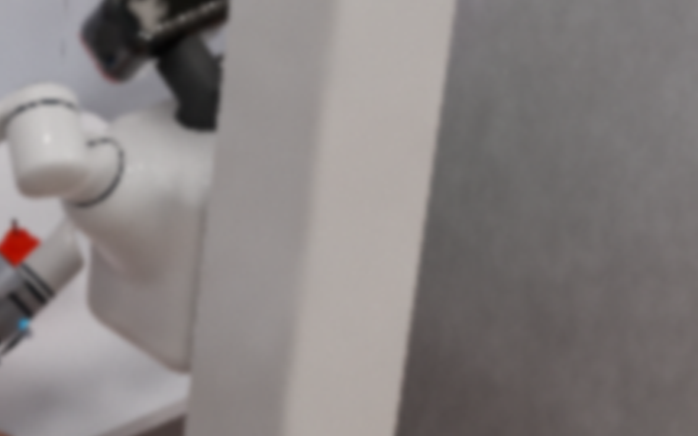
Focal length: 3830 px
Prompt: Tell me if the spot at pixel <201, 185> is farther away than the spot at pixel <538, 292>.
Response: no

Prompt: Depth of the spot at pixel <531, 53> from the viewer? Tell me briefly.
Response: Approximately 16.7 feet.

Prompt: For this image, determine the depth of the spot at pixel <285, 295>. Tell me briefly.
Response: I'd say 13.3 feet.

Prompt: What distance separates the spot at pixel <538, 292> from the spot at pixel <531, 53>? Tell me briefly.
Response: Around 1.1 feet, point to point.

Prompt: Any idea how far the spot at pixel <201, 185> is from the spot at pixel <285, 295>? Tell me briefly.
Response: It comes to 0.5 feet.

